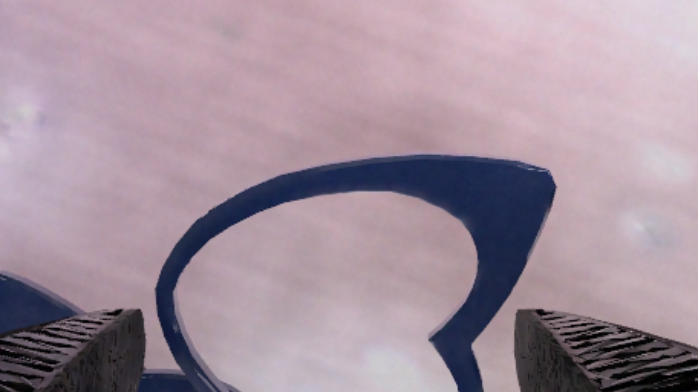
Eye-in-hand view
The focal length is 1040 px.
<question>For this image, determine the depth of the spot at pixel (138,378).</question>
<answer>17.8 cm.</answer>
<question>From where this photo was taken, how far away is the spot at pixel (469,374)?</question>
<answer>17.2 cm.</answer>
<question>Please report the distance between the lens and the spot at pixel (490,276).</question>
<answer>16.2 cm.</answer>
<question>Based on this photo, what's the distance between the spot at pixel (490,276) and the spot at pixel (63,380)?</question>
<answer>6.5 cm.</answer>
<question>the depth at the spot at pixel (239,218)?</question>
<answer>16.6 cm.</answer>
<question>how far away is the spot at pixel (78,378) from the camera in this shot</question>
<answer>14.3 cm.</answer>
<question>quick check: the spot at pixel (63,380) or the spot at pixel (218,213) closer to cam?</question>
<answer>The spot at pixel (63,380).</answer>
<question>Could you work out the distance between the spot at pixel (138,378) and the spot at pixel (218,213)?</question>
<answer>3.4 cm.</answer>
